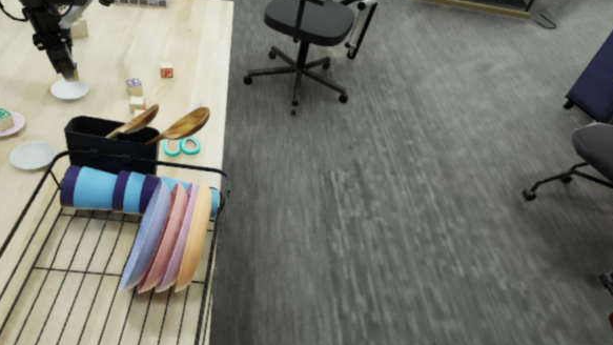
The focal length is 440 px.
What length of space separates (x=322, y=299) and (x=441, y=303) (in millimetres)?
500

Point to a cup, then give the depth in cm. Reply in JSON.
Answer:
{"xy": [68, 203], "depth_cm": 73.3}

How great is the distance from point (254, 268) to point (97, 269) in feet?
3.54

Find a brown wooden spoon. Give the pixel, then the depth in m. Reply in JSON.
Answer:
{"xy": [199, 118], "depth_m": 0.727}

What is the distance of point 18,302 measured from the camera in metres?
0.66

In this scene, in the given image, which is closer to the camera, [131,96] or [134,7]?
[131,96]

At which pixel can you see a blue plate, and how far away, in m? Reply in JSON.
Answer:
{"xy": [162, 205], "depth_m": 0.622}

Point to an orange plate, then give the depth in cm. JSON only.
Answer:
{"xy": [192, 249], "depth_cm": 60.9}

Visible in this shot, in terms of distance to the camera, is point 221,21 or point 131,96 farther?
point 221,21

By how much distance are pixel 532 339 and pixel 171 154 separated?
5.342 ft

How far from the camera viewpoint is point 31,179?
2.704 ft

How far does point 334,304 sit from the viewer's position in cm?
172.9

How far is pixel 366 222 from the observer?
2.06 m

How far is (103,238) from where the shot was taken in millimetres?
767

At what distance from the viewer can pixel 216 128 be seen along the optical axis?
1.03 meters

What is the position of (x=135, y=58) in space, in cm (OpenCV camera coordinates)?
(-45.4, -30.2, 116.4)

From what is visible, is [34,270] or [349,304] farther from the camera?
[349,304]

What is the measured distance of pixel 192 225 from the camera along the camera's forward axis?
0.61 m

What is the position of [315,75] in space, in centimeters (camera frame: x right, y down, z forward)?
(5.7, -58.6, 266.5)

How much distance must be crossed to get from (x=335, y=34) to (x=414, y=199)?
0.94 meters

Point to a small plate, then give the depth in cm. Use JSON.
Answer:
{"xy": [33, 157], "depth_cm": 85.7}

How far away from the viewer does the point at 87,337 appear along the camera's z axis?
64.7 cm
